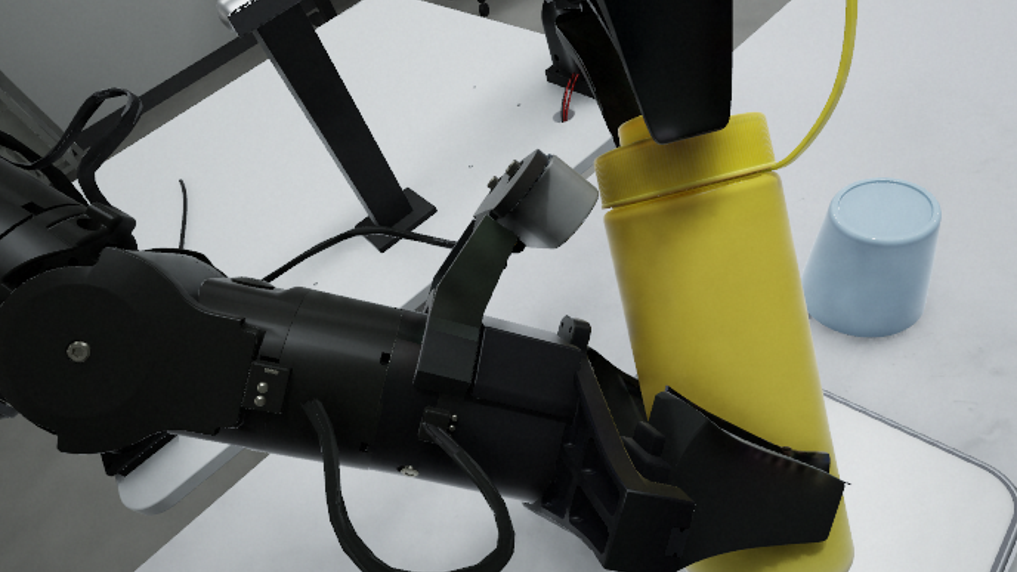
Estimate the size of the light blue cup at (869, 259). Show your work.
True size ≈ 10.2 cm
Endpoints: (854, 336), (886, 177)
Apparent size = √((886 - 854)² + (336 - 177)²) = 162 px
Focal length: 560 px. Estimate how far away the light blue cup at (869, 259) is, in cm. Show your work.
Depth = focal length × true size / apparent size = 560 × 10.2 / 162 = 35.3 cm
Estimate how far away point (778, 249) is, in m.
0.18
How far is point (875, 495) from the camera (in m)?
0.28
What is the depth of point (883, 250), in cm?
32.0
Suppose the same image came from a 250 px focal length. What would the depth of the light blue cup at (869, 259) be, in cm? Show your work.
Depth = focal length × true size / apparent size = 250 × 10.2 / 162 = 15.7 cm
